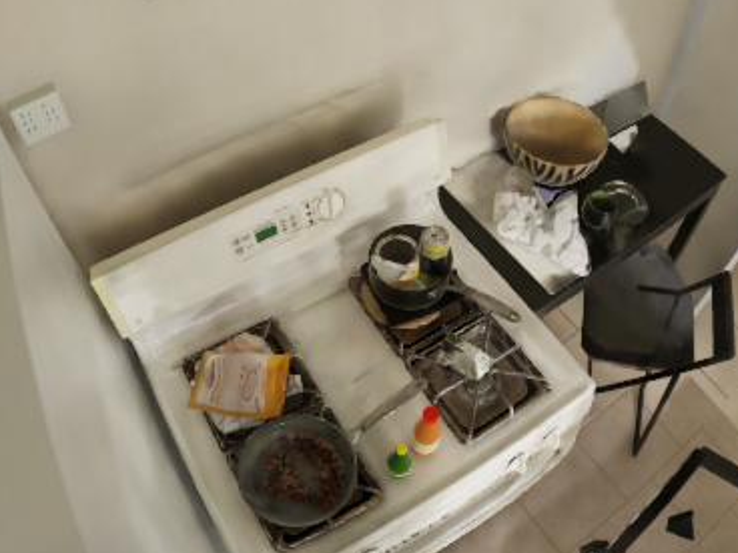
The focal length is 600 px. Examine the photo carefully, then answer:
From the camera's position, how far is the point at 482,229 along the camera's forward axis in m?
1.597

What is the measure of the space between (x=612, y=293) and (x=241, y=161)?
4.203 ft

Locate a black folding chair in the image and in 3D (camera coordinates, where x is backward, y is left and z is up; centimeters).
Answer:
(646, 305), at (-183.5, -91.6, -11.1)

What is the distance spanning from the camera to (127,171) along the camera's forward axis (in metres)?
1.098

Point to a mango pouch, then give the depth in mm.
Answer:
(219, 375), 1083 mm

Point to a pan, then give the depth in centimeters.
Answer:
[277, 429], 104.6 centimeters

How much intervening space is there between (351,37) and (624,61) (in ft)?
3.940

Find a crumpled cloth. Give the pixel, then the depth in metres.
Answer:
(518, 219), 1.588 metres

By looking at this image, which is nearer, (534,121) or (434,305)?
(434,305)

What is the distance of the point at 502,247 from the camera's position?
156.0cm

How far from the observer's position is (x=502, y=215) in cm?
160.7

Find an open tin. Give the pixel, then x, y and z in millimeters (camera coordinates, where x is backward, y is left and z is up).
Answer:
(400, 261), at (-1207, -63, 30)

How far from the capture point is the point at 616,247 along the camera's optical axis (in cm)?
155.3

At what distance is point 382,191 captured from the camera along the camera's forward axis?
1.203m

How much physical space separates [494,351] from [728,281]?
78.2cm

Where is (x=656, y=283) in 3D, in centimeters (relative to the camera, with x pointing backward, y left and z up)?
(-188.1, -97.9, -4.1)

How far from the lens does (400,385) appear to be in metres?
1.159

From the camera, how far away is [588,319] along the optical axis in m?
1.818

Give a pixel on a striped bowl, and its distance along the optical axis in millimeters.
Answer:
(540, 125), 1743 millimeters

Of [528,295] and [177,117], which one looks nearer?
[177,117]

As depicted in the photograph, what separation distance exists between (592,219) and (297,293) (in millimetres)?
831

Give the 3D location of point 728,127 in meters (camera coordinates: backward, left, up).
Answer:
(-1.853, -1.313, 0.509)

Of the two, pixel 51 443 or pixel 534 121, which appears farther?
pixel 534 121
